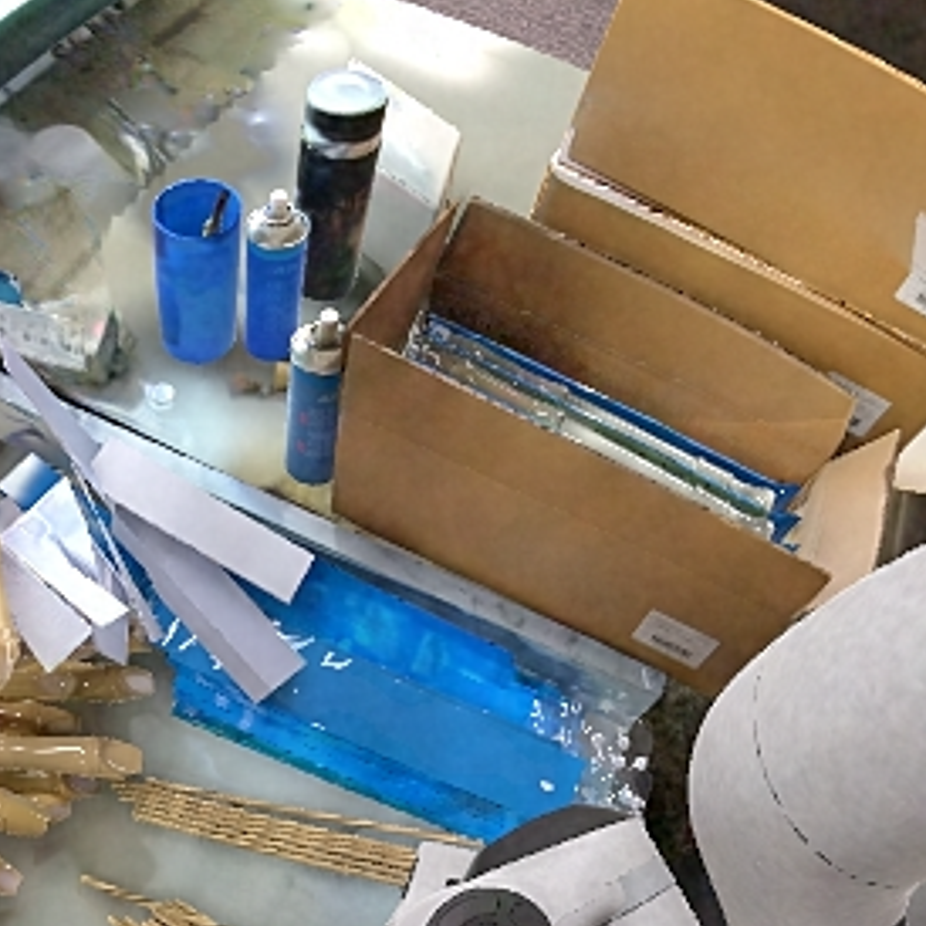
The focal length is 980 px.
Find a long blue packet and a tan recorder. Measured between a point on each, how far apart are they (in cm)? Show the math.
Long blue packet: at (772, 491), depth ≈ 79.0 cm
Tan recorder: at (5, 802), depth ≈ 63.4 cm
Gap in the image plane ≈ 63.1 cm
Depth gap = 79.0 - 63.4 = 15.6 cm
Distance = √(gap in the image plane² + depth gap²) = √(63.1² + 15.6²) = 65.0 cm
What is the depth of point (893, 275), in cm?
67.2
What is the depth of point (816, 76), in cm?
57.7
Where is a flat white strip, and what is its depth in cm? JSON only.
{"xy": [268, 572], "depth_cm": 76.8}
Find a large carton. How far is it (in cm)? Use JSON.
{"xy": [853, 180], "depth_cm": 62.6}
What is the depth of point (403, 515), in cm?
77.3
